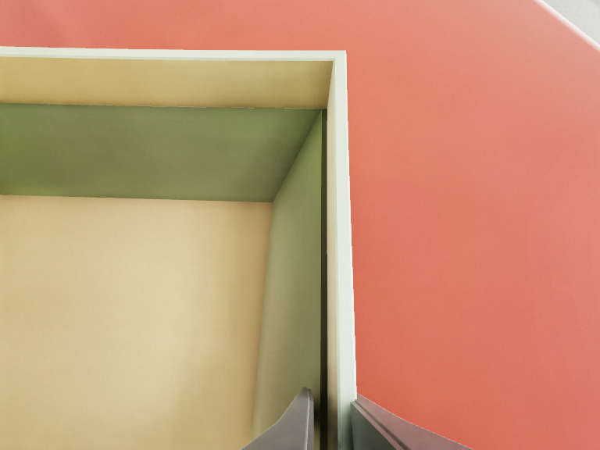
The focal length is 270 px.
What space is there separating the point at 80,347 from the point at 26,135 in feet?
0.361

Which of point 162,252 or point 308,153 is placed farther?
point 162,252

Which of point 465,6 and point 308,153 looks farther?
point 465,6

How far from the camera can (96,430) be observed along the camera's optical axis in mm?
125

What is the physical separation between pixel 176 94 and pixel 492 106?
20.5 cm

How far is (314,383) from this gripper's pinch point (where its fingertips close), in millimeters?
5

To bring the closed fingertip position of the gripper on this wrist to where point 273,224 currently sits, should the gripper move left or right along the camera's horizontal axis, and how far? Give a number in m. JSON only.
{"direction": "left", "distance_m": 0.022}

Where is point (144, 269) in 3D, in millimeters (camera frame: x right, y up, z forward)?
(-85, -24, 146)

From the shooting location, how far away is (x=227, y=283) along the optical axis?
0.142m

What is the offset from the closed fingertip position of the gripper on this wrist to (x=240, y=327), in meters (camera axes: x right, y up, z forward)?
(-0.038, 0.003, 0.051)

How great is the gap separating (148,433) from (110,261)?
0.087m

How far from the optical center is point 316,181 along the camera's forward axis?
113mm

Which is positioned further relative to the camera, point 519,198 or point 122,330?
point 519,198

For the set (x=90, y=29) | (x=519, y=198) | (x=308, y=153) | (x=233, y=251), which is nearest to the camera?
(x=308, y=153)

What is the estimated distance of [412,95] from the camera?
191 millimetres

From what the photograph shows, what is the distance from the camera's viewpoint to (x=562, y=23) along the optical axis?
21.1cm

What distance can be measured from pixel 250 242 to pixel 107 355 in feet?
0.294

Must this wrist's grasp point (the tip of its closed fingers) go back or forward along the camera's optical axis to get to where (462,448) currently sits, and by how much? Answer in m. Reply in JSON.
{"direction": "back", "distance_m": 0.049}

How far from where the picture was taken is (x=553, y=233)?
0.536ft

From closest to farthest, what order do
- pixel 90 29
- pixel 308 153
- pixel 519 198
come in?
pixel 308 153
pixel 519 198
pixel 90 29

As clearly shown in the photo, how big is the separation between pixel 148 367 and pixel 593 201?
0.905 feet

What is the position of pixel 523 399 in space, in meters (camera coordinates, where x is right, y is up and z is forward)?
(0.116, -0.090, 0.139)

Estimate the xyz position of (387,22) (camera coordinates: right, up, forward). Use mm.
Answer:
(69, 159, 211)

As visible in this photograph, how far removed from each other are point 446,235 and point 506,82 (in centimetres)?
13.0

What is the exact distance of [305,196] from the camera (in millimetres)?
119

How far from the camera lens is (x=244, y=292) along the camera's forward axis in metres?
0.141

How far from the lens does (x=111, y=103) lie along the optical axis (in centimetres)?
12.4
